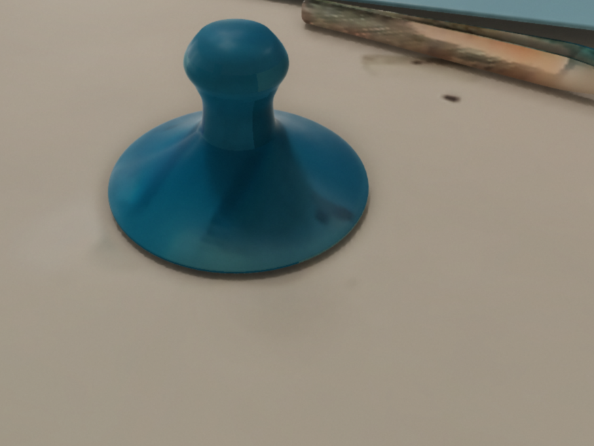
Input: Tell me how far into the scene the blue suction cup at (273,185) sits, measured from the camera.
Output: 5.5 inches.
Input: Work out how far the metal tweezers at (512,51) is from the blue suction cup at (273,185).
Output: 3.4 inches.
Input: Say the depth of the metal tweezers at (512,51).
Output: 7.3 inches.
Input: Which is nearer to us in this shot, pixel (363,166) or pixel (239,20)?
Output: Pixel (239,20).
